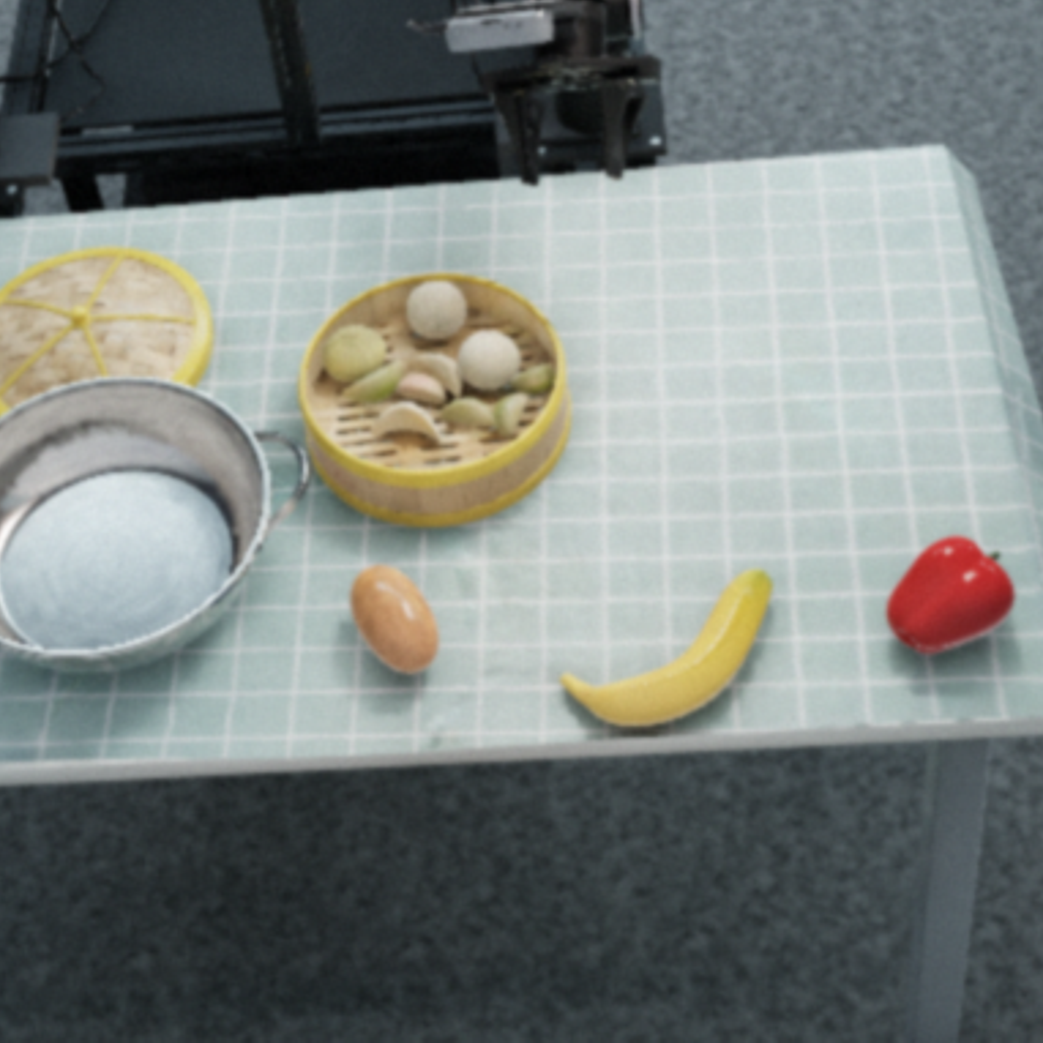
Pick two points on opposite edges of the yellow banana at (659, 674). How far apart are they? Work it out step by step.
Actual size ≈ 14.8 cm
Endpoints: (594, 712), (764, 615)
Size in the image = √((764 - 594)² + (712 - 615)²) = 196 px
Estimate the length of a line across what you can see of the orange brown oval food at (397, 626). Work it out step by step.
Actual size ≈ 9.0 cm
Endpoints: (368, 568), (420, 671)
Size in the image = √((420 - 368)² + (671 - 568)²) = 115 px
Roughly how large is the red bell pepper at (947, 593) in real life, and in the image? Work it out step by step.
Actual size ≈ 9.2 cm
Endpoints: (887, 624), (1001, 567)
Size in the image = √((1001 - 887)² + (624 - 567)²) = 127 px
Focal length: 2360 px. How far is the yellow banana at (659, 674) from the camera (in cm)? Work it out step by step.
Depth = focal length · actual size / size in the image = 2360 · 14.8 / 196 = 178.2 cm
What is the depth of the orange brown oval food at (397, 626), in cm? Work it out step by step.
Depth = focal length · actual size / size in the image = 2360 · 9.0 / 115 = 184.7 cm
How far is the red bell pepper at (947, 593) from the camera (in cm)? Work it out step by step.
Depth = focal length · actual size / size in the image = 2360 · 9.2 / 127 = 171.0 cm
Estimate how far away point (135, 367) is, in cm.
201.9
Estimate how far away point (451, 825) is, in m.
2.545
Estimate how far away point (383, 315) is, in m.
2.014
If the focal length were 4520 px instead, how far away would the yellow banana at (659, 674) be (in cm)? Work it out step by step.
Depth = focal length · actual size / size in the image = 4520 · 14.8 / 196 = 341.3 cm
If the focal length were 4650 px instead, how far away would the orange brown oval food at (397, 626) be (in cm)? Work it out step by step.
Depth = focal length · actual size / size in the image = 4650 · 9.0 / 115 = 363.9 cm
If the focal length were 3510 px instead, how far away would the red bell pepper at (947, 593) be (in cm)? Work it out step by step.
Depth = focal length · actual size / size in the image = 3510 · 9.2 / 127 = 254.3 cm
